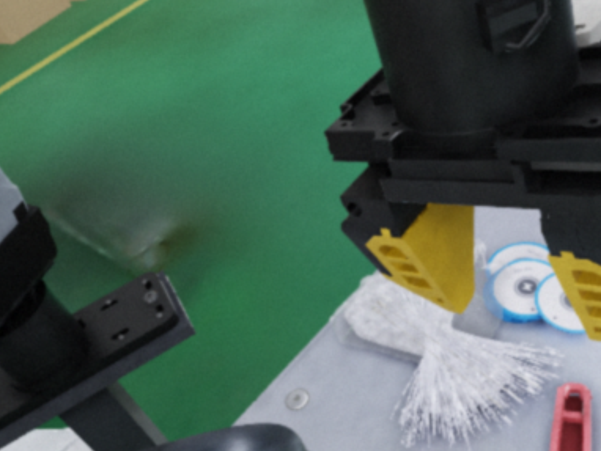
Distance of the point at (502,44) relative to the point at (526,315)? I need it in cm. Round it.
approx 30 centimetres
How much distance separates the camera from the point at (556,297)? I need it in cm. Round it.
43 centimetres from the camera.
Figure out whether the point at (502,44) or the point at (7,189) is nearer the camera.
The point at (502,44) is closer to the camera.
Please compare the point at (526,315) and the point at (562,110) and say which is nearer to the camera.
That's the point at (562,110).
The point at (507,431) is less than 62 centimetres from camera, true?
yep
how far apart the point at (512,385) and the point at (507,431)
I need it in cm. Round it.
It comes to 3 centimetres.
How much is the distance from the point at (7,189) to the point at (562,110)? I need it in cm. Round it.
My estimate is 34 centimetres.
